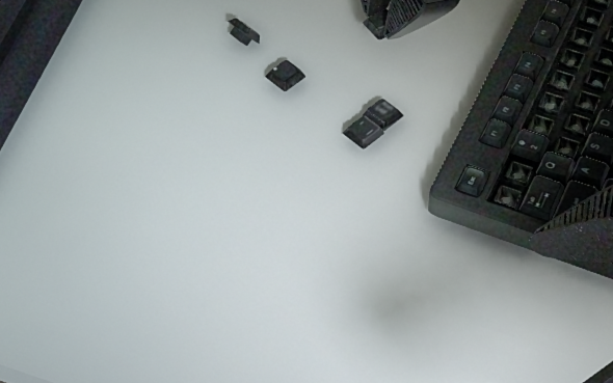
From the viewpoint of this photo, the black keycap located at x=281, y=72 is 100.2 cm away.
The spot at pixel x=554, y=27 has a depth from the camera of 99.8 cm.
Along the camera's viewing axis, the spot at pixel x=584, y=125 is 96.7 cm out.
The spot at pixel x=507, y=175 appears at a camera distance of 93.7 cm.
